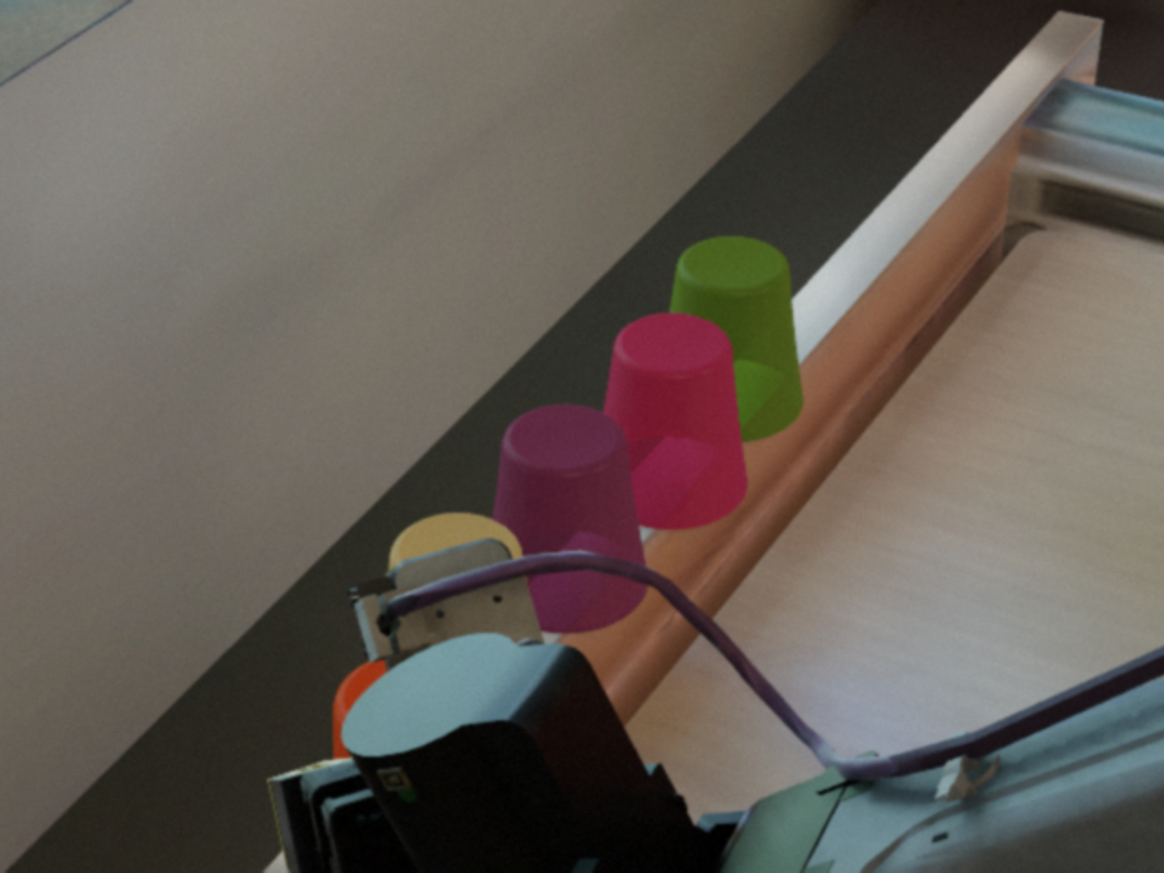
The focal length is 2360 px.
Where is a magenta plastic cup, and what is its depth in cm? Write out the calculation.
Position in the image: (657, 355)
Opposite edges: (660, 312), (685, 528)
Size in pixels = √((685 - 660)² + (528 - 312)²) = 217 px
True size ≈ 10.5 cm
Distance from the camera = focal length · true size / size in pixels = 2360 · 10.5 / 217 = 114.2 cm
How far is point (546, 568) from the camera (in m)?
0.71
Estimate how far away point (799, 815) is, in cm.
65.2
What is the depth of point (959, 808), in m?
0.59
